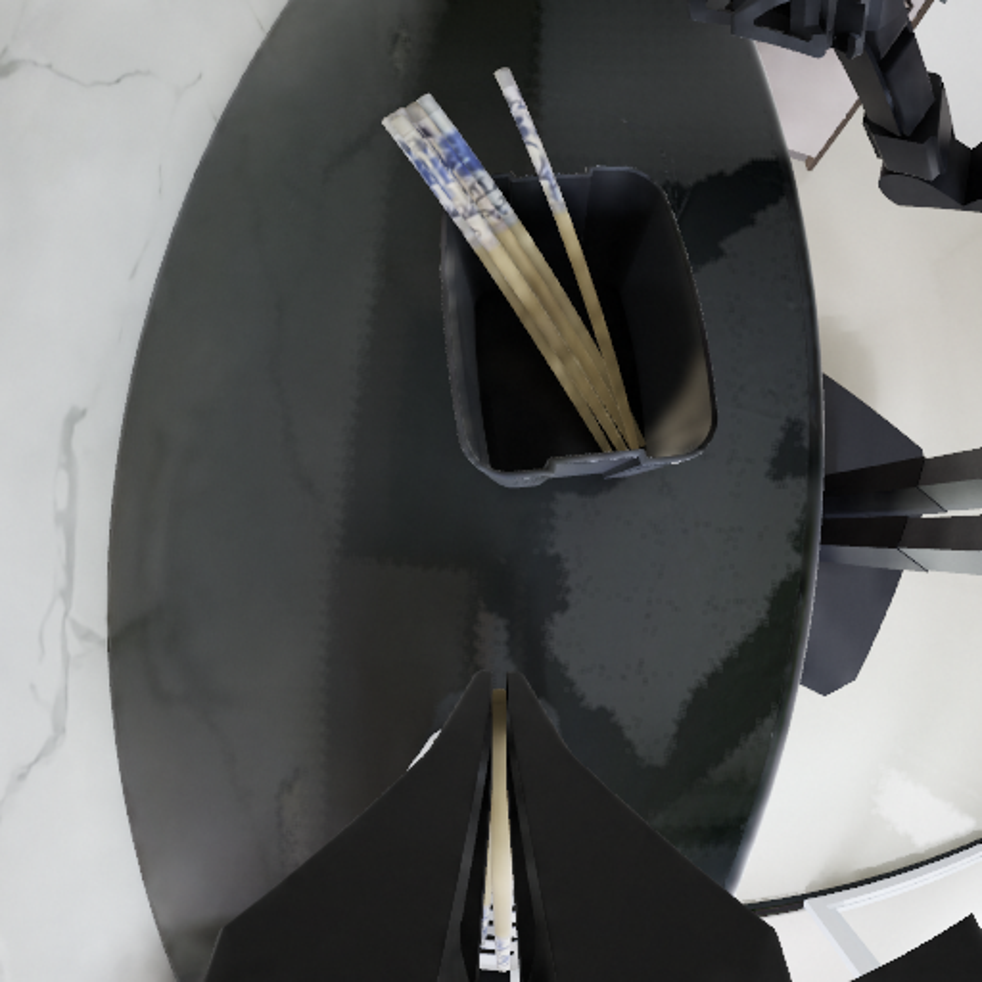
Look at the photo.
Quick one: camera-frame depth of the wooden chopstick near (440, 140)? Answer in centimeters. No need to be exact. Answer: 19
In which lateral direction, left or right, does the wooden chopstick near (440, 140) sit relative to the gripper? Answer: left
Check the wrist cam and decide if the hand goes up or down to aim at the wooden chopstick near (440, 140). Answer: up
